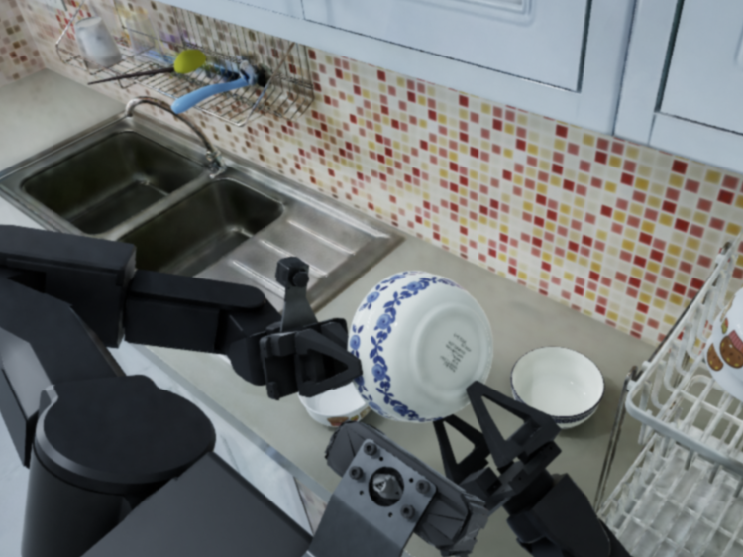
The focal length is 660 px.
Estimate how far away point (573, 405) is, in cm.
114.8
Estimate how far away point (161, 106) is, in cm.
166.9
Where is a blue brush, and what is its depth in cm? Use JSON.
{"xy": [194, 97], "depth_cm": 143.4}
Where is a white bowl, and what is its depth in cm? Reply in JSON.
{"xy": [426, 327], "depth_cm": 60.1}
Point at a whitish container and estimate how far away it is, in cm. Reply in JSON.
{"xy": [106, 54], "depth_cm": 172.5}
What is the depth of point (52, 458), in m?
0.420
